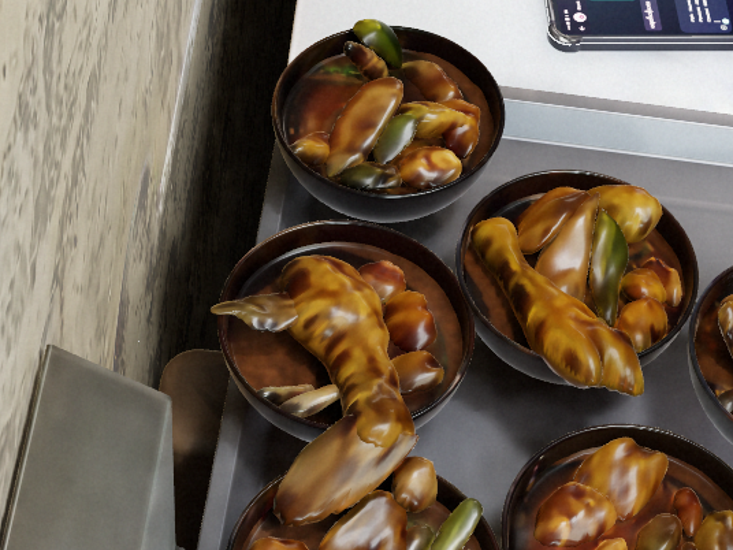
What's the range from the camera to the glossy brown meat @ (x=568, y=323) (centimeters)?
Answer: Roughly 79.0 cm.
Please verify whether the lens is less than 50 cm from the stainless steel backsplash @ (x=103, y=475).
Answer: Nope
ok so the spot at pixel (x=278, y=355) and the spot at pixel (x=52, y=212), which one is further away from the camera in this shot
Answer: The farther one is the spot at pixel (x=278, y=355).
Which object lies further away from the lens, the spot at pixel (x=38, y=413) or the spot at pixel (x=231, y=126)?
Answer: Probably the spot at pixel (x=231, y=126).
